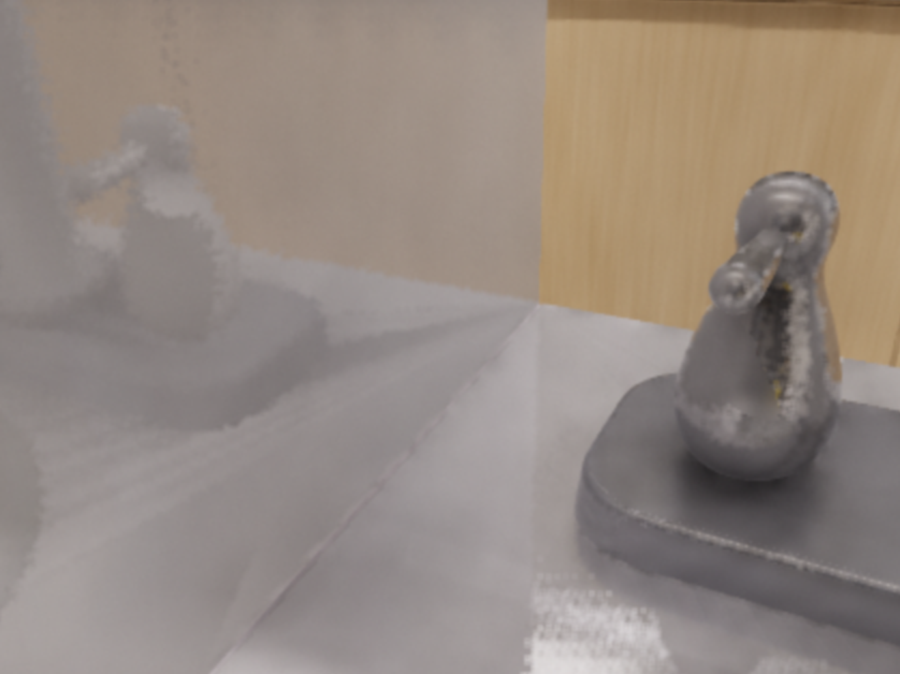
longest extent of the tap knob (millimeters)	51
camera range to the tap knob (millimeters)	162
